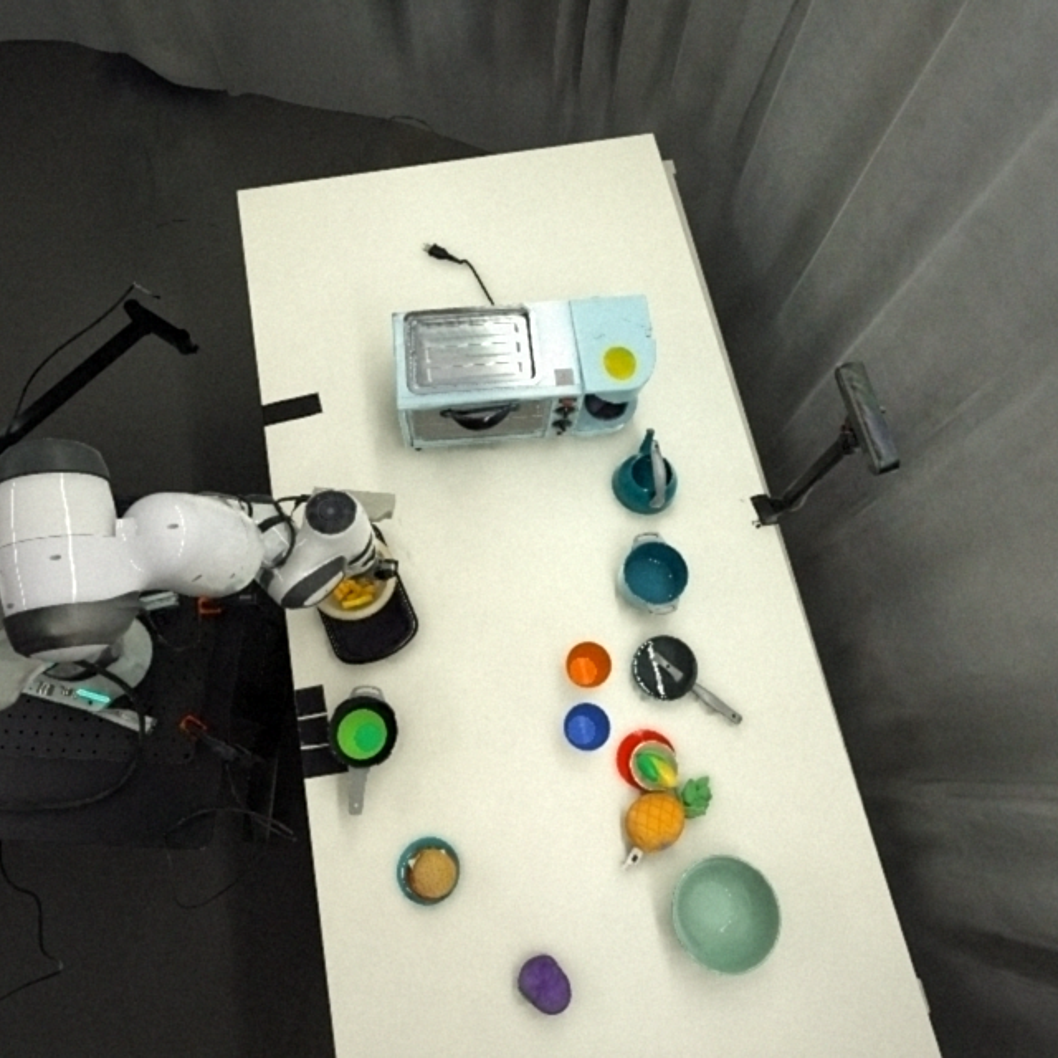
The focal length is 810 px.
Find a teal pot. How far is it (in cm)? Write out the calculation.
Pixel: (648, 564)
Edges: (640, 611), (667, 543)
Span in the image = sqrt((667 - 640)^2 + (611 - 543)^2) = 73 px
Real span ≈ 13.0 cm
Distance from the camera = focal length * real span / span in the image = 810 * 13.0 / 73 = 144.2 cm
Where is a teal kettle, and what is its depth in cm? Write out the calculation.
Pixel: (643, 485)
Edges: (625, 508), (666, 458)
Span in the image = sqrt((666 - 625)^2 + (508 - 458)^2) = 65 px
Real span ≈ 12.6 cm
Distance from the camera = focal length * real span / span in the image = 810 * 12.6 / 65 = 157.0 cm
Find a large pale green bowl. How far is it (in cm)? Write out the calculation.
Pixel: (728, 918)
Edges: (671, 915), (781, 915)
Span in the image = 781 - 671 = 110 px
Real span ≈ 16.9 cm
Distance from the camera = focal length * real span / span in the image = 810 * 16.9 / 110 = 124.4 cm
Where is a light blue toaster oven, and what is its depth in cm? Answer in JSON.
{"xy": [582, 364], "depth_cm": 139.0}
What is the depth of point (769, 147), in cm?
164.2
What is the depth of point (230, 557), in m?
0.868
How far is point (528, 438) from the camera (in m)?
1.538
